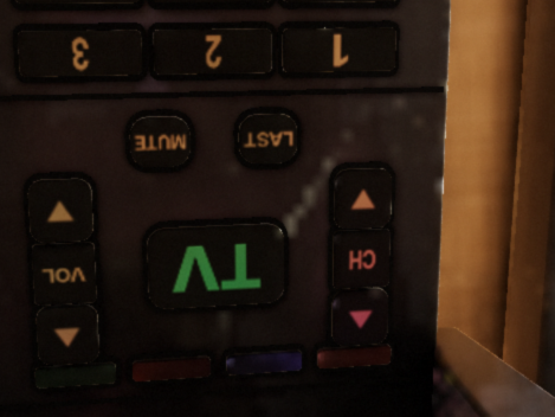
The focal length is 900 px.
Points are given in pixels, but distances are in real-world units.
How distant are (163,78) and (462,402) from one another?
46 mm

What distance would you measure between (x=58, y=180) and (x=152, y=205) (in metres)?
0.01

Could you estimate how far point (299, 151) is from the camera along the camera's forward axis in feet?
0.32

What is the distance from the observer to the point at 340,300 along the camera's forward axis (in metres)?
0.10

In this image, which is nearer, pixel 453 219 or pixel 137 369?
pixel 137 369

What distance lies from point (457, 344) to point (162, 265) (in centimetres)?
3.7

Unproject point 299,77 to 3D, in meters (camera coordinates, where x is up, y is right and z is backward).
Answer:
(0.014, 0.002, -0.096)

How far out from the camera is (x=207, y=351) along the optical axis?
0.335ft

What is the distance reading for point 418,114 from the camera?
3.92 inches

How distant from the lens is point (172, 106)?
0.10 metres

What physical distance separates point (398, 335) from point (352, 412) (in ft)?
0.04

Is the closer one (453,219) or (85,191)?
(85,191)

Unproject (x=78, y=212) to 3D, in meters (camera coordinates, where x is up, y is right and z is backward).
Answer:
(0.000, -0.021, -0.095)

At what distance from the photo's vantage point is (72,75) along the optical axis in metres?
0.09

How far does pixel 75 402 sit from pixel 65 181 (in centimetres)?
2.5

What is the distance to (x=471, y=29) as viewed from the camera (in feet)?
0.46

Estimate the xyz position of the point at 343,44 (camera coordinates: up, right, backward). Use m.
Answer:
(0.018, 0.007, -0.096)

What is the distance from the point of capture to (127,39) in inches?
3.62

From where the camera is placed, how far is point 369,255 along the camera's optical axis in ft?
0.33
